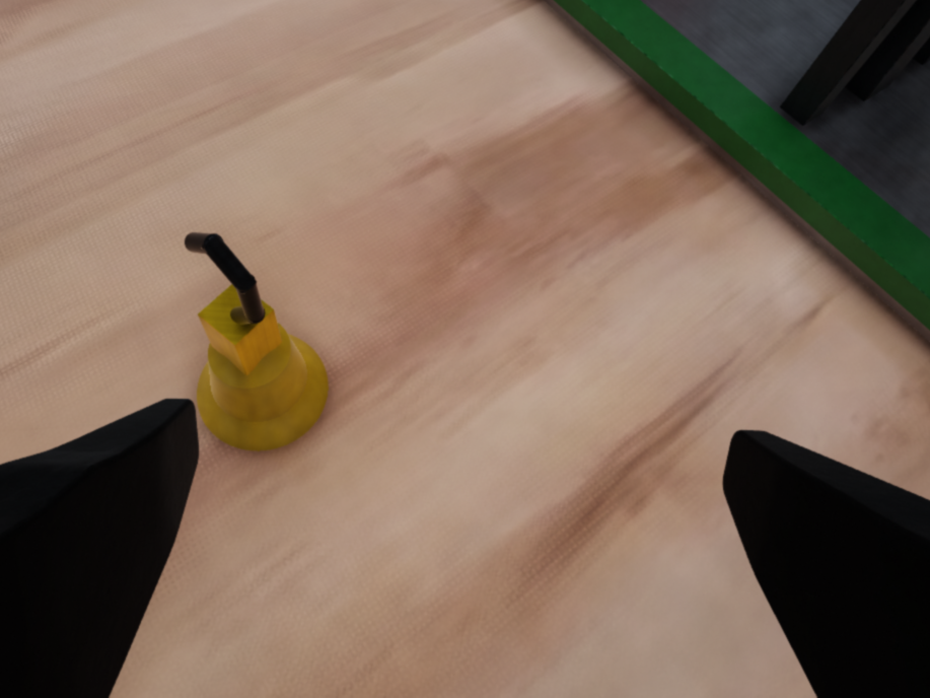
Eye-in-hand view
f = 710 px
The up/down move of the end effector in its own frame that lines it up with pixel (x=543, y=233) is 7 millimeters up.
The jaws are nearer to one of pixel (x=437, y=248) and the bell near (x=283, y=400), namely the bell near (x=283, y=400).
The approach depth from the fingertips to pixel (x=543, y=233) is about 125 millimeters.
In the gripper frame, the vertical correction needed to align with pixel (x=458, y=484) is 45 millimeters down.
Counting only the direction the gripper points, pixel (x=458, y=484) is ahead of the jaw tips by 63 millimeters.
The side of the gripper that pixel (x=543, y=233) is on is the right.
